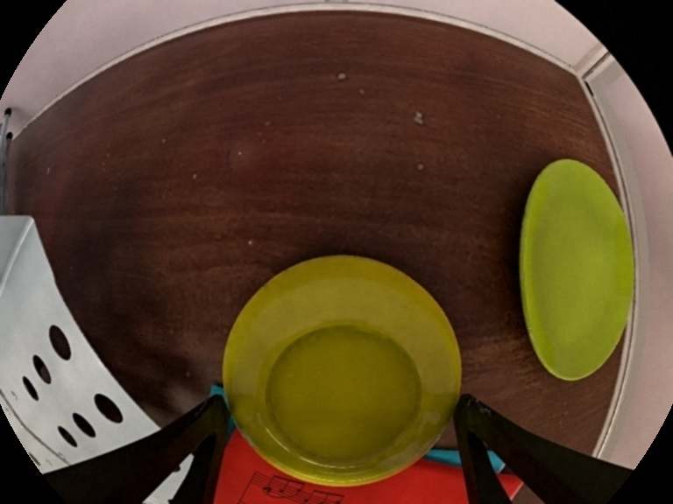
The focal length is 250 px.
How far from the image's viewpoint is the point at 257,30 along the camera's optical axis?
0.504 feet

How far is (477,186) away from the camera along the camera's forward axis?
0.442 feet

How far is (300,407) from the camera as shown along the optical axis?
7.2 cm

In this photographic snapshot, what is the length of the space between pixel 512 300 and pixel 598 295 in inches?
3.89

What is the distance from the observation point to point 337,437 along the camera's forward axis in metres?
0.069

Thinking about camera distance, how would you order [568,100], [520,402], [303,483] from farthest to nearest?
1. [568,100]
2. [520,402]
3. [303,483]

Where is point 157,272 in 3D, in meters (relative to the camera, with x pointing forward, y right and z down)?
(0.132, -0.113, 0.013)

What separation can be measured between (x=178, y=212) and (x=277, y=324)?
10.9cm

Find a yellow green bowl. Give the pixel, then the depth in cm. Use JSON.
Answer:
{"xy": [329, 391], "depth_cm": 7.3}

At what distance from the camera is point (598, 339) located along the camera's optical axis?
113mm

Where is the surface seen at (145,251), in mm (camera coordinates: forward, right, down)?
(134, -124, 0)

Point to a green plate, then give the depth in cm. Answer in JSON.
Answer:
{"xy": [578, 253], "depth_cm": 12.5}

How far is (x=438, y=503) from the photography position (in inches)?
3.81

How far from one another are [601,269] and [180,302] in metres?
0.304

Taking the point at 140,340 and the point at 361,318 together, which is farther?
the point at 140,340

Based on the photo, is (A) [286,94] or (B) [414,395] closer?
(B) [414,395]

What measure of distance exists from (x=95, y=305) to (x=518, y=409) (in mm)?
317

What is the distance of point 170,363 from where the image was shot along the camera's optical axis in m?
0.126

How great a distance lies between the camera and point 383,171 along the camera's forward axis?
0.136m
